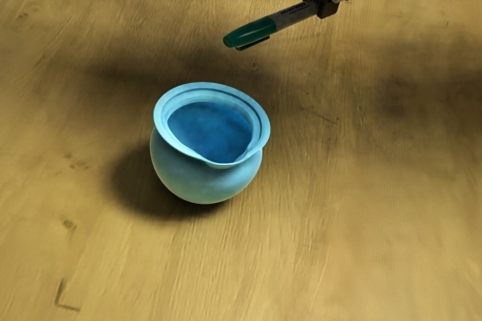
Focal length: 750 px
- Find the true width of the small blue pot. A rough figure will do.
- About 10 cm.
- How far does the camera sit from the small blue pot? A rough figure will do.
- About 71 cm.
- How far does the camera sit from the marker @ <306, 11>? A rough figure will do.
- About 73 cm.
